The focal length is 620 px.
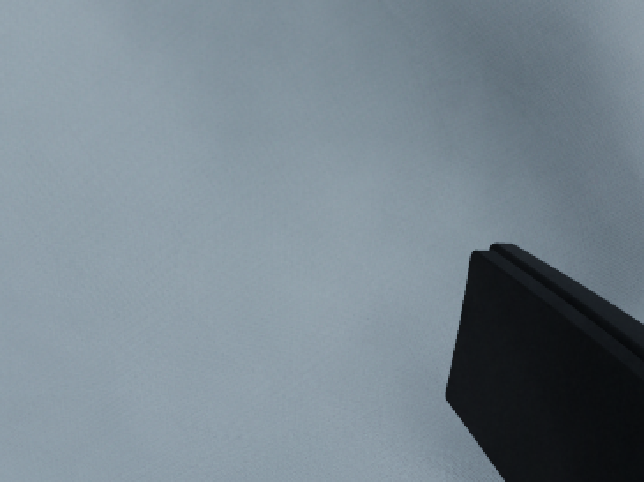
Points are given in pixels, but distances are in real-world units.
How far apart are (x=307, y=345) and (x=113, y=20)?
16.2cm

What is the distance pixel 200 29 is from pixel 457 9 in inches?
4.19

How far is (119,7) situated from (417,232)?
6.08 inches

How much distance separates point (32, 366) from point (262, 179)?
132mm

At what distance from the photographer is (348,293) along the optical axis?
0.275 m

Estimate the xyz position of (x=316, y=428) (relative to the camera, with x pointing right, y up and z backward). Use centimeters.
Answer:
(-0.1, -9.0, -29.2)

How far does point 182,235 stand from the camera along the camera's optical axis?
0.252 meters

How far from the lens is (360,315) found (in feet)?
0.916

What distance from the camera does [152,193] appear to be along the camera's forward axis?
0.245 metres

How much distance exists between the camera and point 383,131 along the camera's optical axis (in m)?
0.258

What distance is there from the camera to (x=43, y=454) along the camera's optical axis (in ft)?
0.876

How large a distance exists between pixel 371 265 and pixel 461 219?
0.151 feet

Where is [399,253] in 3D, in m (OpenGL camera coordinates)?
(0.034, -0.005, -0.274)

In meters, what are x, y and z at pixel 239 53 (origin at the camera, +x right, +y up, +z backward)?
(-0.030, 0.074, -0.237)

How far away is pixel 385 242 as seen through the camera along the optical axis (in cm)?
27.2

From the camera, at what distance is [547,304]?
64 millimetres

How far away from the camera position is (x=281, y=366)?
279 mm
